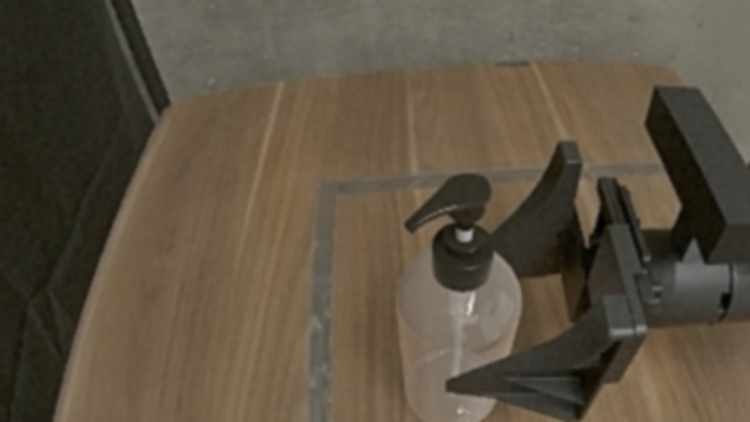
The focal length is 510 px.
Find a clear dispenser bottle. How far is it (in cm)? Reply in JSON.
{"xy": [433, 319], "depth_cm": 25.8}
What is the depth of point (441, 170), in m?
0.528
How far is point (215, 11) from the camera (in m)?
0.572
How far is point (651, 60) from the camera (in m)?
0.647
